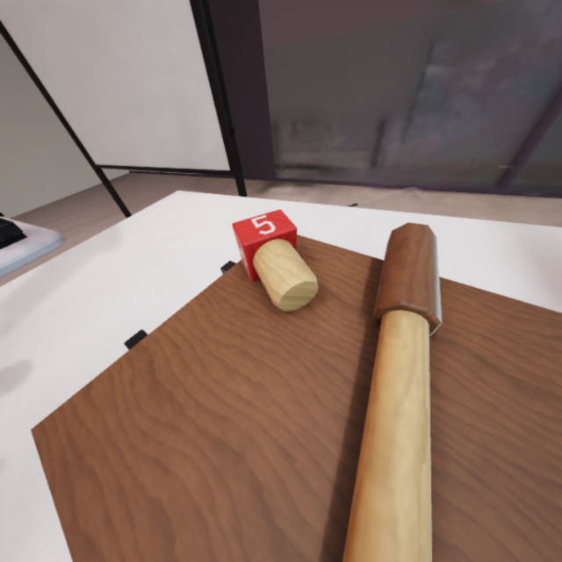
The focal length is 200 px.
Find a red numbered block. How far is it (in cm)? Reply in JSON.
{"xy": [286, 275], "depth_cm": 8.7}
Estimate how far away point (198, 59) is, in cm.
56.8
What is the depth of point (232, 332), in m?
0.10
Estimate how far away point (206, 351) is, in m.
0.09
